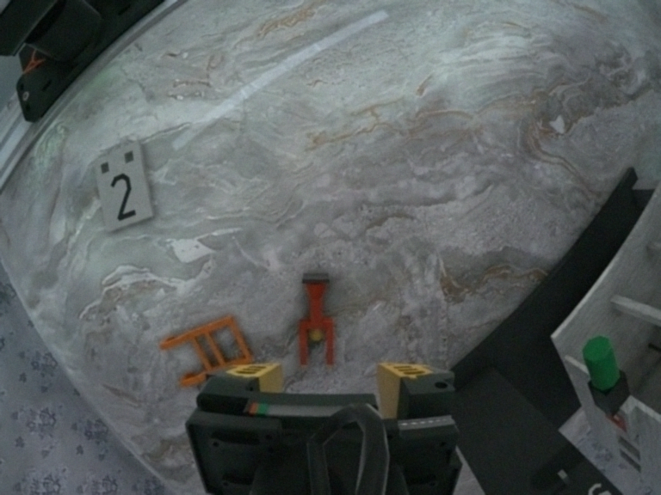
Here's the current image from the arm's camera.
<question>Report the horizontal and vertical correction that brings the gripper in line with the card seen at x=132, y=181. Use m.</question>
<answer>Left: 0.166 m; up: 0.132 m</answer>
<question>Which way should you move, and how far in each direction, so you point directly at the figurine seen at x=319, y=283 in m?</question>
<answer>Left: 0.007 m; up: 0.051 m</answer>
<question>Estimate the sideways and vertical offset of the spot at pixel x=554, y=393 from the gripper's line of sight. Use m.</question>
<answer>Right: 0.255 m; down: 0.092 m</answer>
